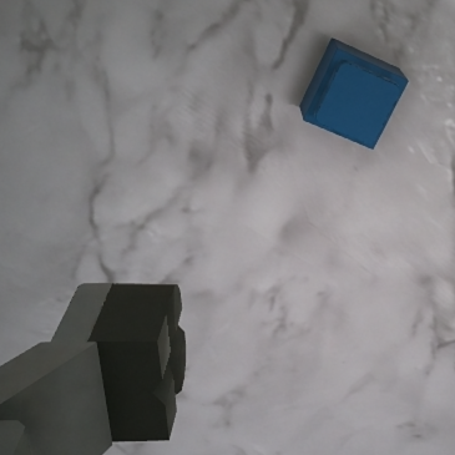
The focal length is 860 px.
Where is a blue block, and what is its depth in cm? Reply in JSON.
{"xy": [342, 91], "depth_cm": 33.2}
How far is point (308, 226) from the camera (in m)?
0.380
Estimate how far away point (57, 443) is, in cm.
11.2
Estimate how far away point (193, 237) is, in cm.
37.5
